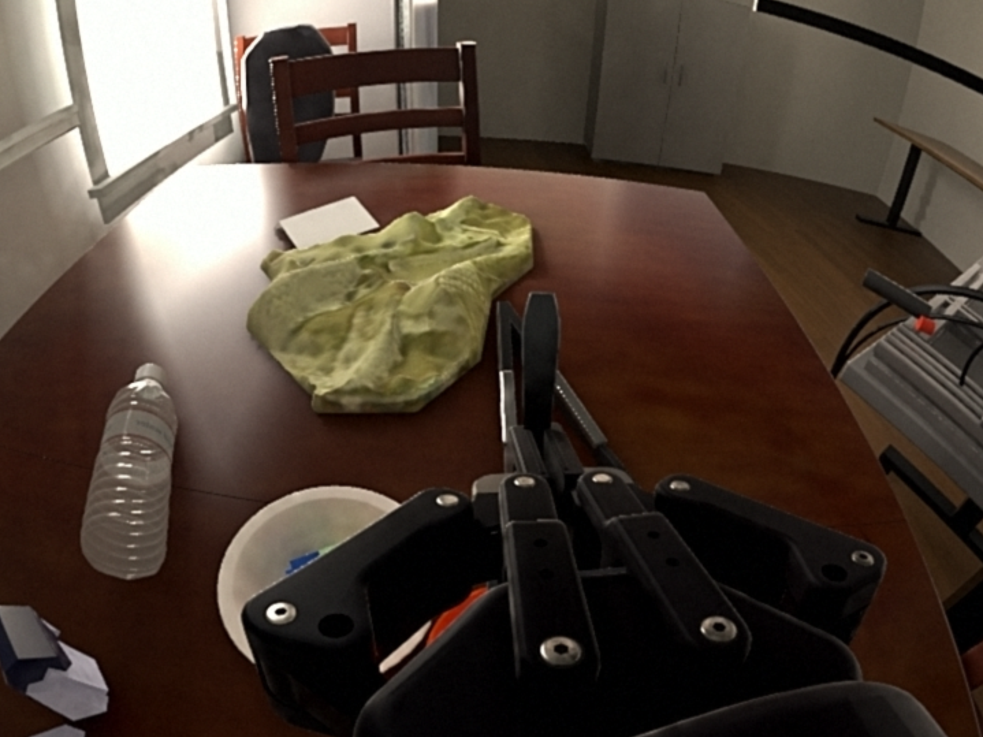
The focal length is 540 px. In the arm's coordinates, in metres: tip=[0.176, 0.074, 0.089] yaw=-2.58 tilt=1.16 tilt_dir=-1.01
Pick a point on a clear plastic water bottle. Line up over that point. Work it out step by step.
Clear plastic water bottle: at (115, 490)
Going straight down, the gripper lands at: (506, 595)
Offset right in the picture ≈ -0.247 m
Offset up in the picture ≈ 0.071 m
Picture right, in the arm's axes = (cos(yaw), sin(yaw)) = (cos(-2.58), sin(-2.58)) = (-0.846, -0.533)
Picture up, in the arm's axes = (-sin(yaw), cos(yaw)) = (0.533, -0.846)
Move = offset right · picture right + offset up · picture up = -0.247 · (-0.846, -0.533) + 0.071 · (0.533, -0.846) = (0.247, 0.072) m
New position = tip + move = (0.176, 0.074) + (0.247, 0.072) = (0.423, 0.146) m
Length of the move = √(0.247² + 0.072²) = 0.257 m
Lined up before the move (within 0.02 m)? 0.257 ≥ 0.02, so no
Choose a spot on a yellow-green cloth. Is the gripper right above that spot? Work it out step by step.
Yellow-green cloth: at (429, 302)
Going straight down, the gripper lands at: (506, 595)
Offset right in the picture ≈ -0.040 m
Offset up in the picture ≈ 0.305 m
Picture right, in the arm's axes = (cos(yaw), sin(yaw)) = (cos(-2.58), sin(-2.58)) = (-0.846, -0.533)
Picture up, in the arm's axes = (-sin(yaw), cos(yaw)) = (0.533, -0.846)
Move = offset right · picture right + offset up · picture up = -0.040 · (-0.846, -0.533) + 0.305 · (0.533, -0.846) = (0.196, -0.237) m
New position = tip + move = (0.176, 0.074) + (0.196, -0.237) = (0.372, -0.163) m
Length of the move = √(0.196² + (-0.237)²) = 0.308 m
Lined up (within 0.02 m)? 0.308 ≥ 0.02, so no
